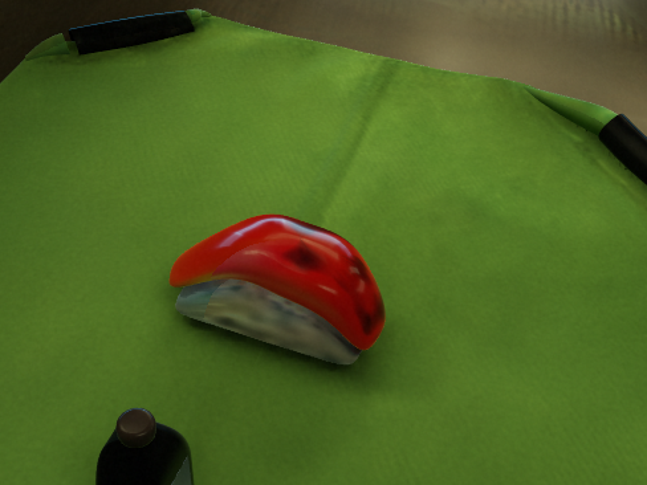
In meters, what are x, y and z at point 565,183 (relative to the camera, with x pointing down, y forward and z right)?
(-0.021, 0.314, 0.086)

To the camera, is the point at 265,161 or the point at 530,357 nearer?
the point at 530,357

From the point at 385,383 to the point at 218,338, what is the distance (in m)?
0.05

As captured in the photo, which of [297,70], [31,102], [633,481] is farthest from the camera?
[297,70]

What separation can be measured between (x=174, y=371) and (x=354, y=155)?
112mm

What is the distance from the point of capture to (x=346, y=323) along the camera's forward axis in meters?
0.23

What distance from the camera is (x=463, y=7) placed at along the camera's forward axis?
403 mm

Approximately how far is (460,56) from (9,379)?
228 millimetres

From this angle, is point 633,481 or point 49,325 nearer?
point 633,481

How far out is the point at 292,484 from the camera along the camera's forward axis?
8.83 inches

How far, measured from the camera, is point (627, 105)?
353 millimetres

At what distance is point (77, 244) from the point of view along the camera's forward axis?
11.06 inches

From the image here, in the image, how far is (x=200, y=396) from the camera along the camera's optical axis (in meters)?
0.24

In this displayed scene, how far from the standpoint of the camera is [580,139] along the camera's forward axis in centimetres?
33.2

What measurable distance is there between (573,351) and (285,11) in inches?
8.31

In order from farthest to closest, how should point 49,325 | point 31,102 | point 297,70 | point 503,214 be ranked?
point 297,70, point 31,102, point 503,214, point 49,325

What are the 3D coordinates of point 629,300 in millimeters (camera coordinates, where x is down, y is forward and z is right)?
(18, 276, 95)

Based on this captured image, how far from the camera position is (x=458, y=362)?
25.5 centimetres

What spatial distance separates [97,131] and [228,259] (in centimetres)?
11.2

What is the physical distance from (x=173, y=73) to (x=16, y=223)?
98 millimetres

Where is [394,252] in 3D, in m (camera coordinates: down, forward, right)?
(0.003, 0.285, 0.023)

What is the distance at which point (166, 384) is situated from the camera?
0.800ft
